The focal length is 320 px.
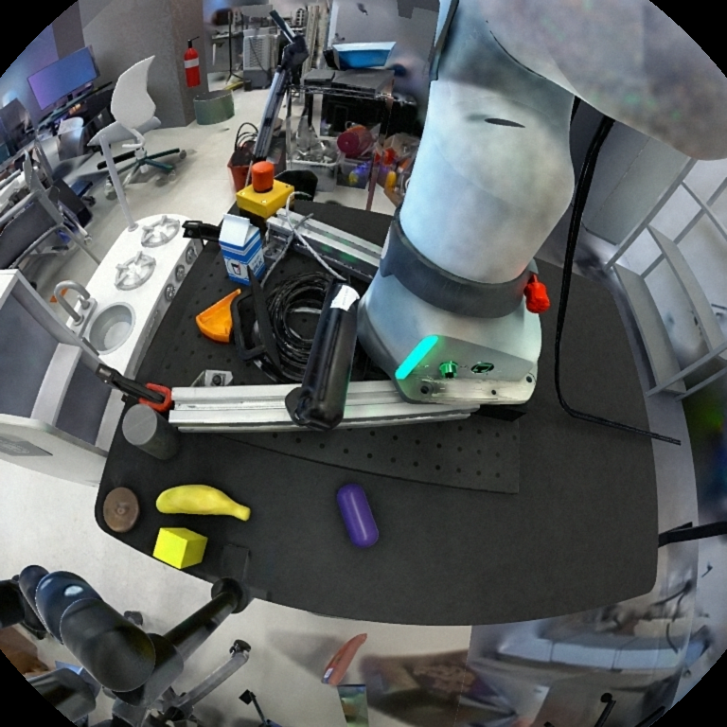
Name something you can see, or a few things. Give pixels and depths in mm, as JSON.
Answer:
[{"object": "gray cylinder", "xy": [146, 429], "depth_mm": 256}, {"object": "black clamp", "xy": [158, 398], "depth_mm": 305}, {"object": "long black cylinder", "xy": [334, 363], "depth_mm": 283}, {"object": "black angular bracket", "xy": [265, 338], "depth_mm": 309}, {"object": "purple eggplant toy", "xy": [363, 523], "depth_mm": 283}]

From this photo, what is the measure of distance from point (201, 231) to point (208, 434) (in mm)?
311

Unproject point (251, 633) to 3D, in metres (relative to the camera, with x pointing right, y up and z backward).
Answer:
(-0.355, -0.854, -0.707)

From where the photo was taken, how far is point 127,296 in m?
0.688

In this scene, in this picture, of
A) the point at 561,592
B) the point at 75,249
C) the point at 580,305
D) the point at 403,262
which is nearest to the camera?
the point at 403,262

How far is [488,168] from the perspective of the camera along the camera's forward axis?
139mm

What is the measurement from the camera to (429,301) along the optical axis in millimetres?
231

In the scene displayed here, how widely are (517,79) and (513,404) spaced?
32.0 cm

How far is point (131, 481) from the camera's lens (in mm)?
282

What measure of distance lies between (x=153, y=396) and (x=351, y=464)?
234 mm

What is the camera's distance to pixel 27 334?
349mm

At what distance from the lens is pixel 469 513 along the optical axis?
326mm

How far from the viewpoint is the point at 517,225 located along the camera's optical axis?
16.0cm

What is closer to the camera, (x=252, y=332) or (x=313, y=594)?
(x=313, y=594)

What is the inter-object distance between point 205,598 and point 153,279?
0.985m

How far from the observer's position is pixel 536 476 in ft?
1.168

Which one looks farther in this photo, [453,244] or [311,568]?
[311,568]

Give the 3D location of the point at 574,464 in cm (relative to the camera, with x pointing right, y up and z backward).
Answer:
(30.0, -14.4, -37.0)
